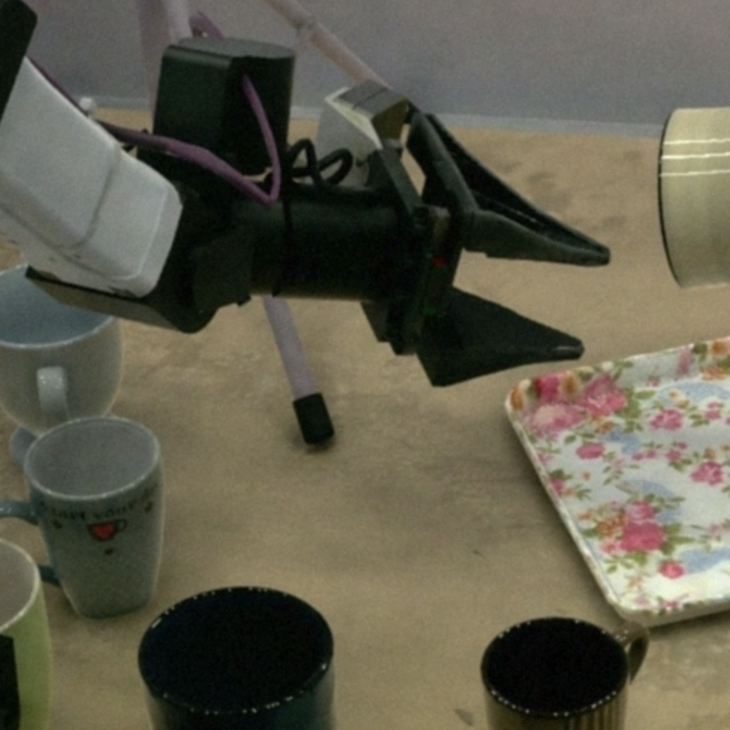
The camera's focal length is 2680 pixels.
Operator: Tell me how far into the scene the grey blue patterned mug seen at column 80, row 501 sits, measured from the camera.
Robot: 4.3 ft
Operator: If you measured straight from the grey blue patterned mug seen at column 80, row 501 to point column 100, row 133 with a ruler, what would you get?
Robot: 0.8 ft
Operator: Find the depth of point column 299, row 328.
Robot: 5.2 ft
Operator: What's the camera depth reading for point column 100, row 133?
Robot: 3.7 ft
Operator: From point column 673, row 162, how far is point column 299, row 328?
Robot: 1.2 ft
